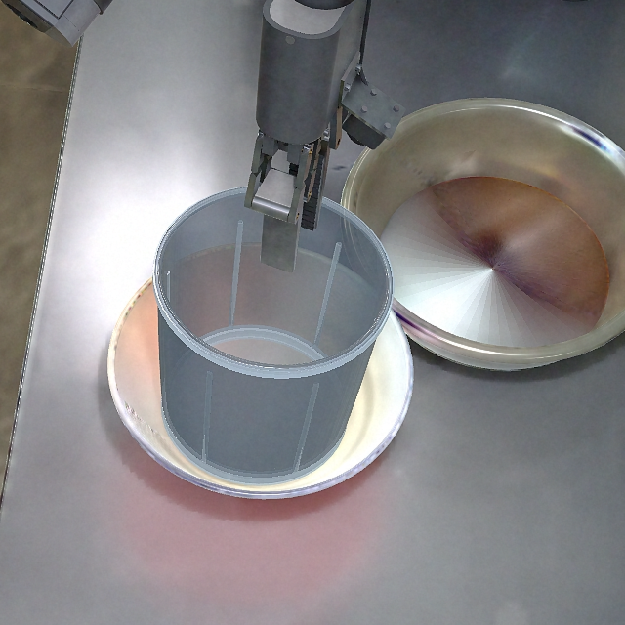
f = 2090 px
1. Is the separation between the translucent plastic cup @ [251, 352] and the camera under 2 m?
Yes.
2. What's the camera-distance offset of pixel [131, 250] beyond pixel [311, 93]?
~0.42 m.
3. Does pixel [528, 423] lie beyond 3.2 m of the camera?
No.
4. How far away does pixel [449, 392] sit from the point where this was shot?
~1.50 m.
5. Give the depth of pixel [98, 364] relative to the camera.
~1.49 m.
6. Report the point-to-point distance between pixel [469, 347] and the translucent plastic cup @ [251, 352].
~0.15 m.
